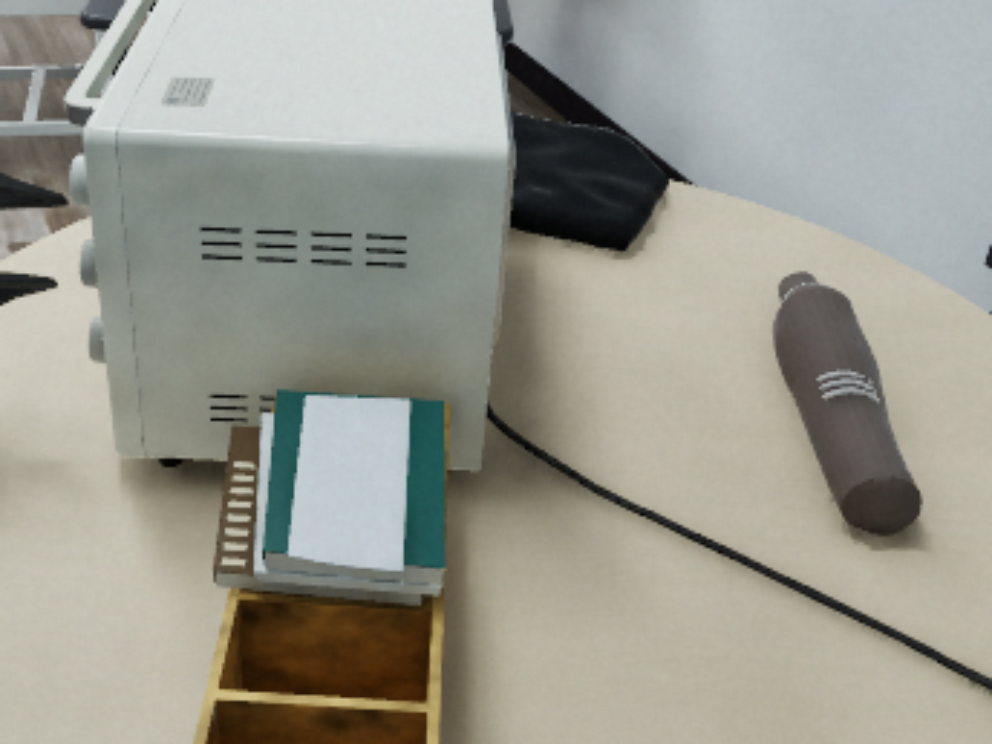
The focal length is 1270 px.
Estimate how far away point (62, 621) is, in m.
0.797
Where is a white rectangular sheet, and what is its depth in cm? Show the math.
Location: (350, 459)
Endpoints: (297, 479), (405, 485)
Apparent size = √((405 - 297)² + (485 - 479)²) = 108 px
Actual size ≈ 6.3 cm
Depth = focal length × actual size / apparent size = 1270 × 6.3 / 108 = 74.1 cm
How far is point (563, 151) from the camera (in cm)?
136.4
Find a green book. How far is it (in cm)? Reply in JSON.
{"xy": [428, 569], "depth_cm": 67.9}
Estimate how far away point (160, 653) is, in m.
0.779
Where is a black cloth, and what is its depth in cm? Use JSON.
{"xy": [592, 194], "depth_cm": 127.5}
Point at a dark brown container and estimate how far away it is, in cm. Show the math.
Location: (840, 390)
Endpoints: (802, 420), (882, 387)
Apparent size = √((882 - 802)² + (420 - 387)²) = 87 px
Actual size ≈ 6.6 cm
Depth = focal length × actual size / apparent size = 1270 × 6.6 / 87 = 96.3 cm
